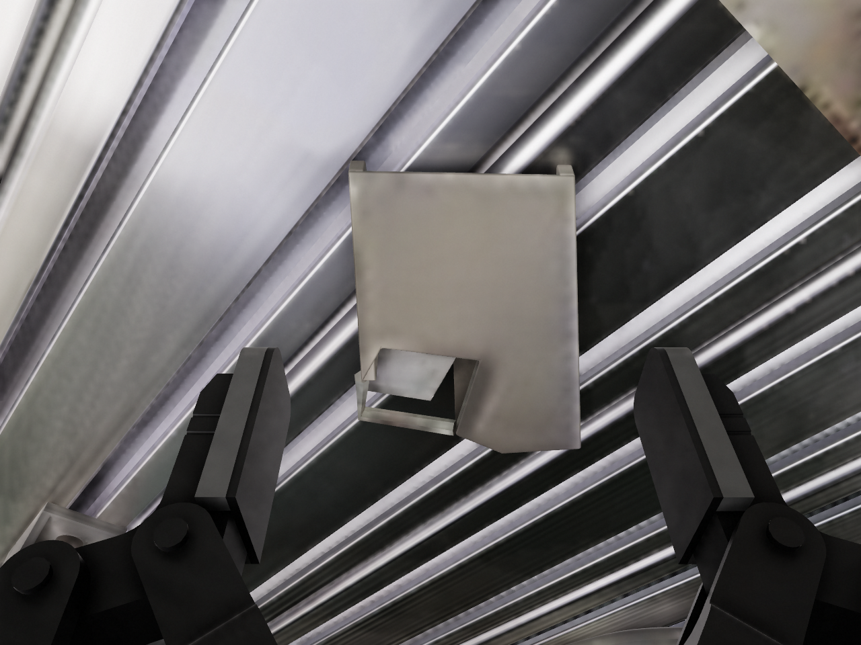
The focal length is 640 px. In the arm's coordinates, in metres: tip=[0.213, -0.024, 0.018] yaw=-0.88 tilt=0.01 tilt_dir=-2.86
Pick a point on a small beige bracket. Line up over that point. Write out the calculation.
Small beige bracket: pixel (436, 262)
Going straight down, the gripper lands at: (458, 265)
Error right in the image ≈ -0.005 m
Error up in the image ≈ 0.020 m
Image right, in the arm's axes = (cos(yaw), sin(yaw)) = (cos(-0.88), sin(-0.88)) = (0.637, -0.771)
Image up, in the arm's axes = (-sin(yaw), cos(yaw)) = (0.771, 0.637)
Move = error right * image right + error up * image up = -0.005 * (0.637, -0.771) + 0.020 * (0.771, 0.637) = (0.012, 0.017) m
Goal = tip + move = (0.213, -0.024) + (0.012, 0.017) = (0.225, -0.007) m
Length of the move = sqrt(0.012^2 + 0.017^2) = 0.021 m
Lined up before the move (within 0.02 m)? 0.021 >= 0.02, so no
